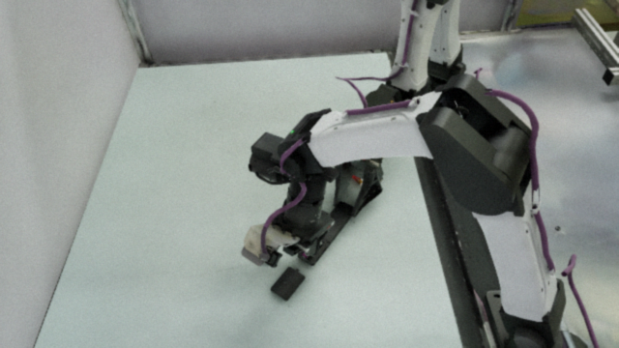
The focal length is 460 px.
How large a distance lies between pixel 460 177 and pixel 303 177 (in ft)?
0.764

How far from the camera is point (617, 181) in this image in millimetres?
934

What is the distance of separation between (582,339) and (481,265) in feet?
0.607

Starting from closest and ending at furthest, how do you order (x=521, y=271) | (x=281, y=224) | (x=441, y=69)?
(x=521, y=271)
(x=281, y=224)
(x=441, y=69)

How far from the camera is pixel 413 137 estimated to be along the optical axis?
0.486m

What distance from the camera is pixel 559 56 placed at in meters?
1.226

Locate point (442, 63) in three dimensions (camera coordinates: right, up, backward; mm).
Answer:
(280, 233, -965)

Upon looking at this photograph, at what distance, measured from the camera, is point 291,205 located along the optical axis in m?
0.661

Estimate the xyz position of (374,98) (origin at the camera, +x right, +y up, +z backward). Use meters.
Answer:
(0.118, 0.138, -0.831)

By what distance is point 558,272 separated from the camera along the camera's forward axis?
2.639 feet

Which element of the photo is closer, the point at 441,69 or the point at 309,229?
the point at 309,229

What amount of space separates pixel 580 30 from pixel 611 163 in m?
0.517

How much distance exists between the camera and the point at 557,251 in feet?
2.727

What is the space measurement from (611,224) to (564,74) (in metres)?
0.473

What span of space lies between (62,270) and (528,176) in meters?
0.824

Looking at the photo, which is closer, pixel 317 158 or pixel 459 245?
pixel 317 158

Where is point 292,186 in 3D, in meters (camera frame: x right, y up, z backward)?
(-0.025, -0.018, -0.686)

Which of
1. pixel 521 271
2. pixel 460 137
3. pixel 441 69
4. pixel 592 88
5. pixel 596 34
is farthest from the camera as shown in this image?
pixel 596 34

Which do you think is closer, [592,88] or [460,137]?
[460,137]

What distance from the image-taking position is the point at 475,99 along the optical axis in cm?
46.9

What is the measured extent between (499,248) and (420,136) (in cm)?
17.9

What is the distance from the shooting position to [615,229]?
85.7 cm

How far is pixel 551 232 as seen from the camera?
0.859 metres
